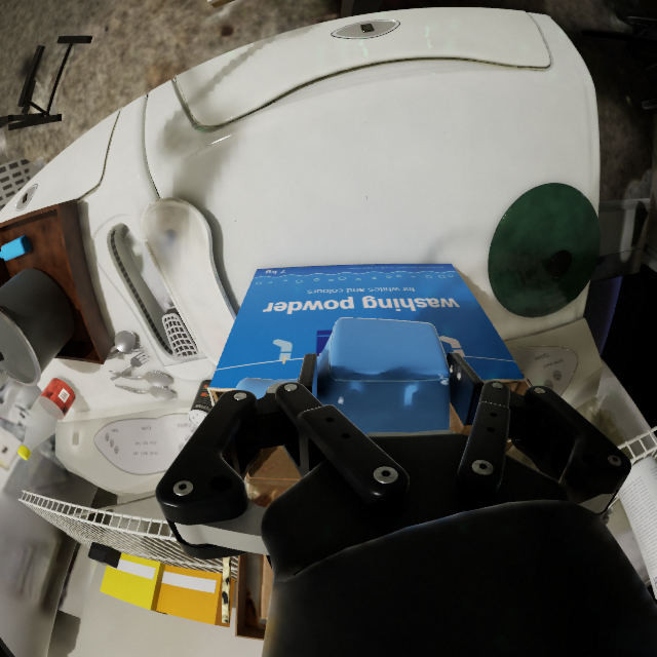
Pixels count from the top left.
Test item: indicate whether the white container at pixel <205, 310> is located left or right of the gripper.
left
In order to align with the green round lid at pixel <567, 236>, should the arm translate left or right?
right
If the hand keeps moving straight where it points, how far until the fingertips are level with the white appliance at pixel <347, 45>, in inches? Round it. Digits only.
10
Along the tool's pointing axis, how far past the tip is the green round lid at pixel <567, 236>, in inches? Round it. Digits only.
11
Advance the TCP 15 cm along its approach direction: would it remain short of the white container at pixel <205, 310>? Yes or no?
yes
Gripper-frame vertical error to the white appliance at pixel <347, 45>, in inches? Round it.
up by 13
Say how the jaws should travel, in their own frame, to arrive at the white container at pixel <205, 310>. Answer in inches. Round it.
left by 9, then down by 2, then forward by 12
